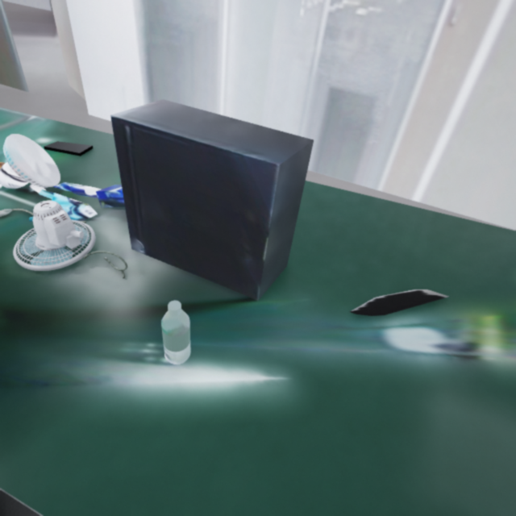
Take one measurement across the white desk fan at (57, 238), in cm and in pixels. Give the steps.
Real span: about 17.0 cm
Opposite edges: (41, 270), (69, 216)
Span in the image = sqrt((69 - 41)^2 + (270 - 216)^2) = 61 px
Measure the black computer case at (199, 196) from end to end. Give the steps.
Real span: about 49.3 cm
Opposite edges: (120, 175), (295, 222)
Span in the image = sqrt((295 - 120)^2 + (222 - 175)^2) = 181 px
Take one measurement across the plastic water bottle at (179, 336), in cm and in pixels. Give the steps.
Real span: about 5.9 cm
Opposite edges: (162, 337), (190, 336)
Span in the image = sqrt((190 - 162)^2 + (337 - 336)^2) = 28 px
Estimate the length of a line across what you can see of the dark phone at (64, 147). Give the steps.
Real span: about 18.0 cm
Opposite edges: (46, 145), (88, 151)
Span in the image = sqrt((88 - 46)^2 + (151 - 145)^2) = 42 px
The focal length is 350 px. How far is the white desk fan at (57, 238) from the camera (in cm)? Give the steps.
Distance = focal length * real span / span in the image = 350 * 17.0 / 61 = 97.5 cm
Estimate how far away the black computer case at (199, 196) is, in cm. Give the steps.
Distance = focal length * real span / span in the image = 350 * 49.3 / 181 = 95.3 cm
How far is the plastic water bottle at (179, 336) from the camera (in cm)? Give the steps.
Distance = focal length * real span / span in the image = 350 * 5.9 / 28 = 73.8 cm
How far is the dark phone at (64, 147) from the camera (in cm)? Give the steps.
Distance = focal length * real span / span in the image = 350 * 18.0 / 42 = 150.0 cm
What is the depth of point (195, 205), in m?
0.909
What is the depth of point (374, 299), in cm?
105.1
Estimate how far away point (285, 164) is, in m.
0.772
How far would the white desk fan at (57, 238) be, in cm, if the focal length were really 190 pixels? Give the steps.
Distance = focal length * real span / span in the image = 190 * 17.0 / 61 = 53.0 cm
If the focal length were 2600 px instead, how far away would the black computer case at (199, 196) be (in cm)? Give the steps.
Distance = focal length * real span / span in the image = 2600 * 49.3 / 181 = 708.2 cm
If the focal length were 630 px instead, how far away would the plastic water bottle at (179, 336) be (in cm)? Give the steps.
Distance = focal length * real span / span in the image = 630 * 5.9 / 28 = 132.8 cm
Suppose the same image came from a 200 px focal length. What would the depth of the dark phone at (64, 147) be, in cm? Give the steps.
Distance = focal length * real span / span in the image = 200 * 18.0 / 42 = 85.7 cm
